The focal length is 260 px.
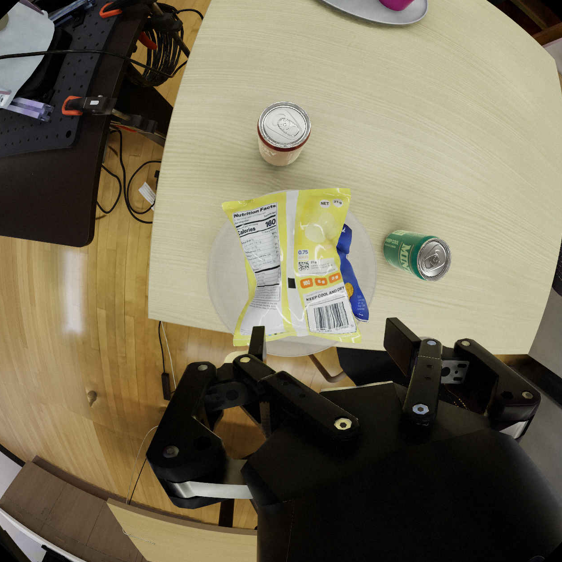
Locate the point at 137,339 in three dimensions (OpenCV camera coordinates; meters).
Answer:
(-0.715, 0.290, 1.168)

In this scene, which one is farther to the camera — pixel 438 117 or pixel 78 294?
pixel 78 294

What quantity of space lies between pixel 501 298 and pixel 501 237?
131 millimetres

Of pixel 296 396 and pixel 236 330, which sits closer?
pixel 296 396

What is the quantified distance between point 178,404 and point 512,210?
61.3 centimetres

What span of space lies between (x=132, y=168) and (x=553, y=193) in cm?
146.7

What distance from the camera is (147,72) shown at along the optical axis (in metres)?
0.450

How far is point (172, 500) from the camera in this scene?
5.9 cm

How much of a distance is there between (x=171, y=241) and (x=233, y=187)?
12.0 centimetres

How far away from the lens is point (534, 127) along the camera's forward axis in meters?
0.329

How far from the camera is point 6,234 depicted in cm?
28.3

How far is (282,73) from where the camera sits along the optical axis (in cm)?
30.8

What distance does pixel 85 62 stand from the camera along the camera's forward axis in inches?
8.54

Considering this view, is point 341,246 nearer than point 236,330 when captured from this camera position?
No

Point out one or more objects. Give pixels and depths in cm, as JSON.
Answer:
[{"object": "green drink can", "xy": [420, 249], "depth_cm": 27.8}, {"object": "red soft drink can", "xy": [289, 137], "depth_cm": 24.5}, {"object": "yellow snack bag", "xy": [292, 272], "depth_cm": 24.1}]

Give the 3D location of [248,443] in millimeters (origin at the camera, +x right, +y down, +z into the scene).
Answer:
(-192, 971, 1369)

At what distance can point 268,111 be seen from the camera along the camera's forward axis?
9.36 inches

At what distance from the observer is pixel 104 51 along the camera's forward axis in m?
0.199
